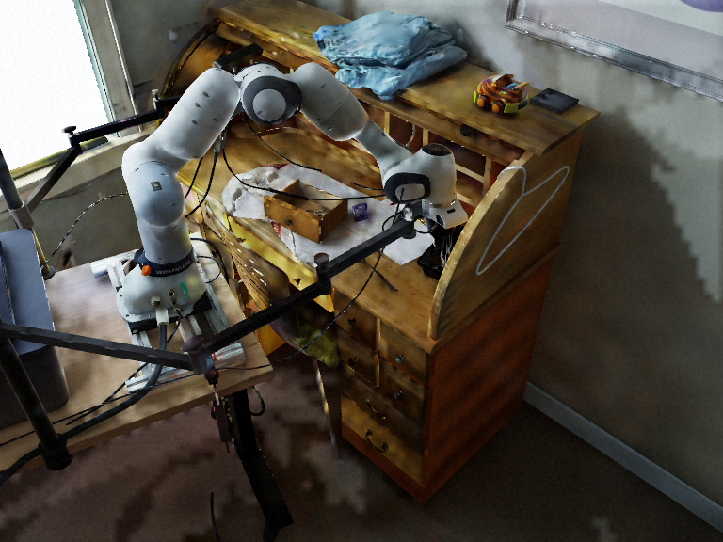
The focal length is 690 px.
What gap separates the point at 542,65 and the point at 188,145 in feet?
3.068

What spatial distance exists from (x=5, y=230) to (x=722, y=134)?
6.703 ft

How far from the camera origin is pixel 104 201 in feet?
7.833

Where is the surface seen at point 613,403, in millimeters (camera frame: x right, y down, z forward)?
(806, 423, 2203)

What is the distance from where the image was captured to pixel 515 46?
1820 millimetres

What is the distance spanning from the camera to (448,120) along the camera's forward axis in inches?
68.86

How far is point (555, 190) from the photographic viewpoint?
5.836ft

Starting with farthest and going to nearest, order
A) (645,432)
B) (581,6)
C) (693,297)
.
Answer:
(645,432), (693,297), (581,6)

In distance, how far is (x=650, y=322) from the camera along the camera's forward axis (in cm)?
194.0

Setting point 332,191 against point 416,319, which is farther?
point 332,191

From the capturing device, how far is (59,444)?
1.478 meters

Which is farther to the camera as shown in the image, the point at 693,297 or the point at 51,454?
the point at 693,297

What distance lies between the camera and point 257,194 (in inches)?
85.44

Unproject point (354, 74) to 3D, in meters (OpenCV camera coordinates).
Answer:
(-0.019, -0.523, 1.833)

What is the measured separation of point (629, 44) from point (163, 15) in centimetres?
144.3

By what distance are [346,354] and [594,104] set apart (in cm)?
97.2

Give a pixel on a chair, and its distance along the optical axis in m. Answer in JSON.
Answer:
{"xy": [265, 292], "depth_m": 2.065}

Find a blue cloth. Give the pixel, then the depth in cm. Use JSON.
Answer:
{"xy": [410, 39], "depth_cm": 177.8}

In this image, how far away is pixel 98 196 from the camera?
2361 millimetres
